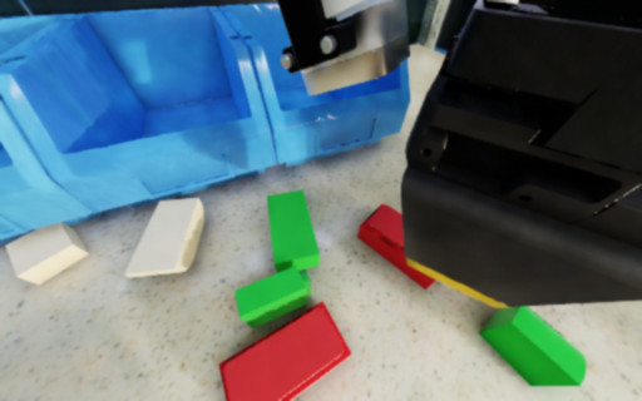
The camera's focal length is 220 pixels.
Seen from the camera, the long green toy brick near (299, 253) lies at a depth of 15.1 cm.
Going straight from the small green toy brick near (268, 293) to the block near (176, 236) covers 8.8 cm.
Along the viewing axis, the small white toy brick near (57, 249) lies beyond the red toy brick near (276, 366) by 5.0 cm.
